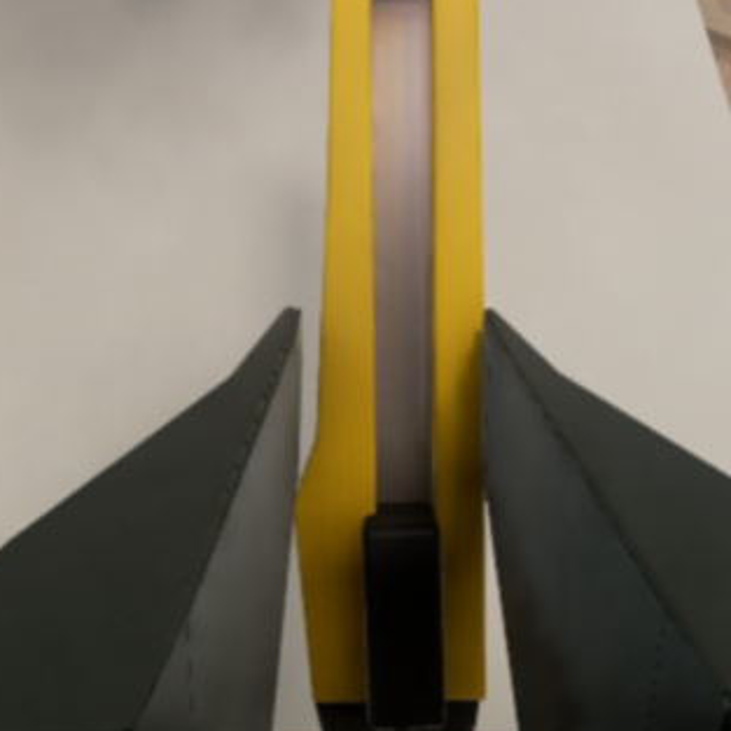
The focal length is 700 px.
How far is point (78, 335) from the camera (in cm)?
21.4
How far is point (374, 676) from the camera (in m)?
0.112
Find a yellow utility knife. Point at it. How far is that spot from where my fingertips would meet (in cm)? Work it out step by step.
Where the fingertips would meet: at (390, 383), depth ~ 12.3 cm
Yellow utility knife: at (412, 190), depth ~ 11.7 cm
Forward = object depth - fingertip depth = 11.7 - 12.3 = -0.6 cm
Right of the fingertips ~ 0.3 cm
Down from the fingertips ~ -3.3 cm
Distance = sqrt(forward**2 + right**2 + down**2) = sqrt((-0.6)**2 + 0.3**2 + (-3.3)**2) = 3.4 cm
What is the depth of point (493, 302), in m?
0.283
